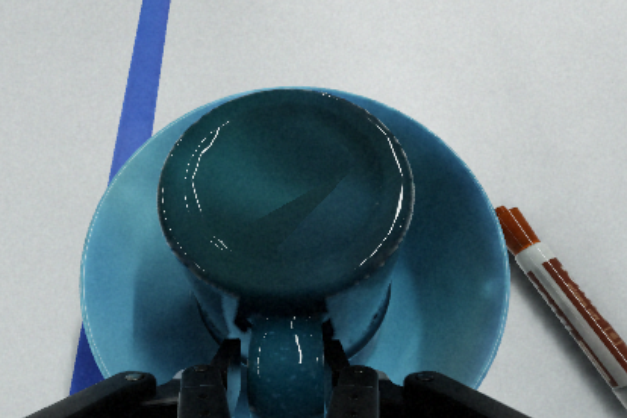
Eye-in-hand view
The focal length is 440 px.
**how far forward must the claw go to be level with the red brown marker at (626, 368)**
26 mm.

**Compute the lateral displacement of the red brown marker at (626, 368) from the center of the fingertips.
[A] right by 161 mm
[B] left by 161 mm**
A

